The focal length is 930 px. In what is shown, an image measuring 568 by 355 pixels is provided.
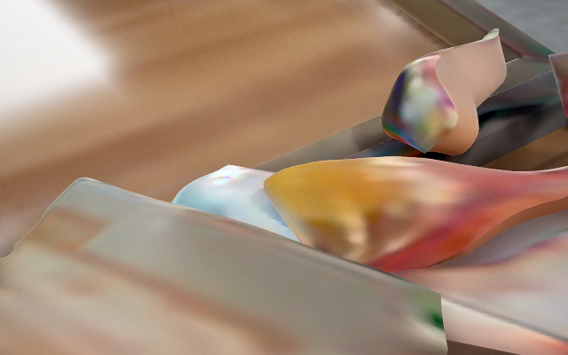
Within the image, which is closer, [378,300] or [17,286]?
[378,300]

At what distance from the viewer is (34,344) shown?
0.31 meters

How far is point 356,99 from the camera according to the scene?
0.54 metres

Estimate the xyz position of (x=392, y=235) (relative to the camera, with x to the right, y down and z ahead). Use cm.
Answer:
(4.1, 2.2, 35.4)

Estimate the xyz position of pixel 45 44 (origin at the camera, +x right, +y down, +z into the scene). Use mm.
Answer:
(-142, -79, 552)

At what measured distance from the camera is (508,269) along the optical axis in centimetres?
33.8

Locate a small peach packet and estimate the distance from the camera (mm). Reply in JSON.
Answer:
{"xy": [458, 75], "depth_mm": 472}

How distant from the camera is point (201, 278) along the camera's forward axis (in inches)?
12.56

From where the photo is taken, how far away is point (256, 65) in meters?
0.56

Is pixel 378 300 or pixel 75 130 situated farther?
pixel 75 130

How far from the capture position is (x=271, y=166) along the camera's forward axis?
45.5 centimetres

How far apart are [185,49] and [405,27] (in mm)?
145

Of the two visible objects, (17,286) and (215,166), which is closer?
(17,286)

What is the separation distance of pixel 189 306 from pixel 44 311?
5.2cm

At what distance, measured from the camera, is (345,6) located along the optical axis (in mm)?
616

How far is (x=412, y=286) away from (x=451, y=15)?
0.32 meters

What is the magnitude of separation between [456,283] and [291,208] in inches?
3.06

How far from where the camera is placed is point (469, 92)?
0.48m
